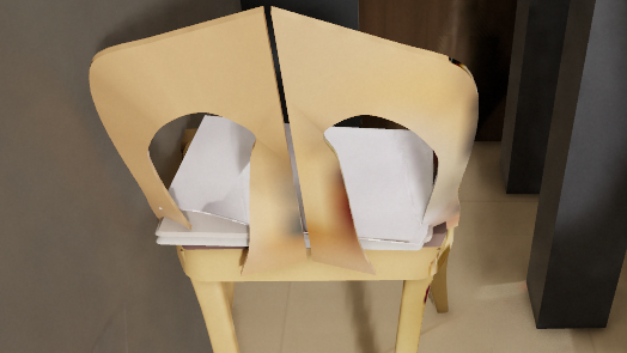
the beige chair near (413, 86) camera range ... 729 mm
depth to point (241, 81) ... 725 mm
nearer item, point (260, 54) vs point (79, 53) ... point (260, 54)
point (79, 53)–the beige chair near (413, 86) distance ... 353 mm
depth to point (346, 134) ... 1082 mm
